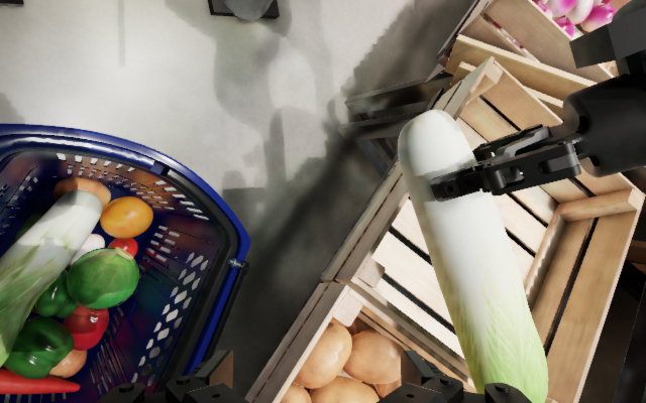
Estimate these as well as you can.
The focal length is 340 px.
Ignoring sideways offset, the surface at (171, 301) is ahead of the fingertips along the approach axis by 0.351 m.
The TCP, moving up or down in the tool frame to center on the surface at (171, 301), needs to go 0.030 m down.
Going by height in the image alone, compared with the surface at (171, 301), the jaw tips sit lower.
